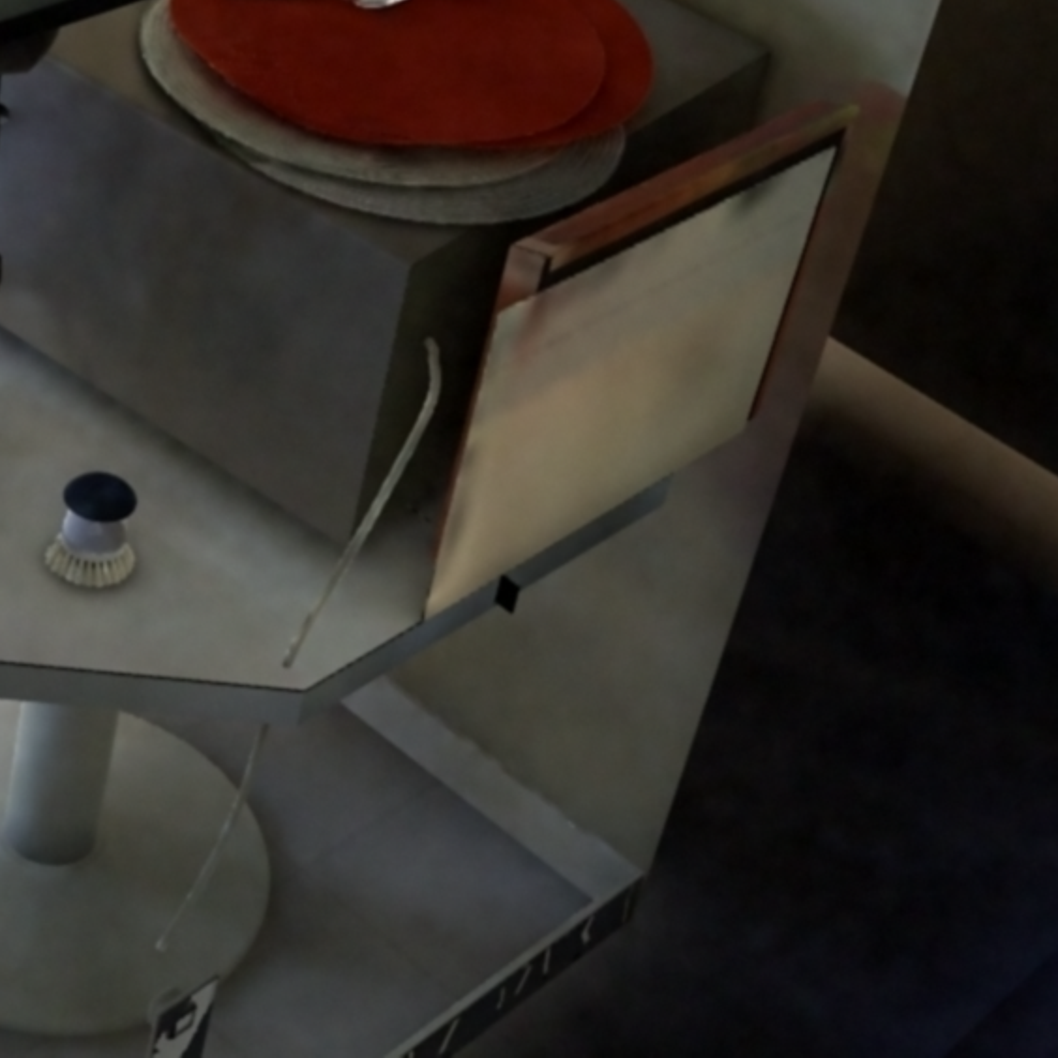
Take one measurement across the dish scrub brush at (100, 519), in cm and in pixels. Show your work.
Actual size ≈ 9.1 cm
Edges: (82, 583), (113, 475)
Size in pixels = √((113 - 82)² + (583 - 475)²) = 112 px
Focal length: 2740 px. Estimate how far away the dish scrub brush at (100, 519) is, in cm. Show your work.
Depth = focal length × actual size / size in pixels = 2740 × 9.1 / 112 = 222.6 cm
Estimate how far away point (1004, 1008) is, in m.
2.972
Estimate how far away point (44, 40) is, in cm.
207.3
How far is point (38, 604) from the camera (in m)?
2.150
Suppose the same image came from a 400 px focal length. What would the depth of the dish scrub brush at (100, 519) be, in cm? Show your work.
Depth = focal length × actual size / size in pixels = 400 × 9.1 / 112 = 32.5 cm
